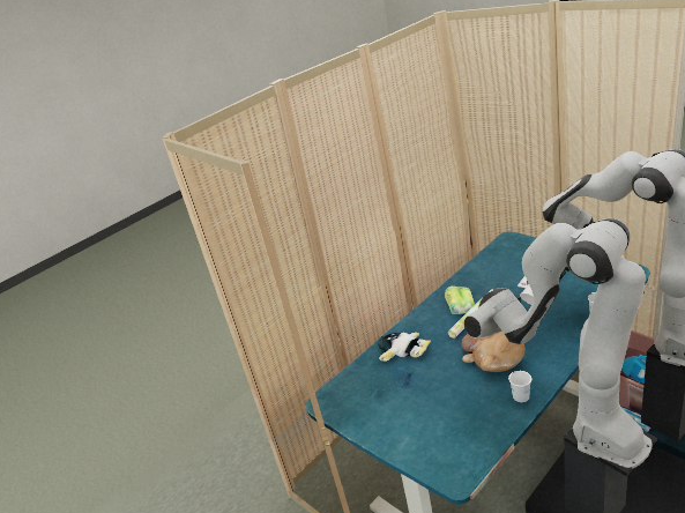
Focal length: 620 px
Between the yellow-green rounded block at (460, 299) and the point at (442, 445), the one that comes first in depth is the point at (442, 445).
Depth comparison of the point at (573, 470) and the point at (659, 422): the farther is the point at (659, 422).
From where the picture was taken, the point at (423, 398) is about 2.19 meters away.
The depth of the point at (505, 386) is 2.16 meters.
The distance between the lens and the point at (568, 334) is 2.32 meters.
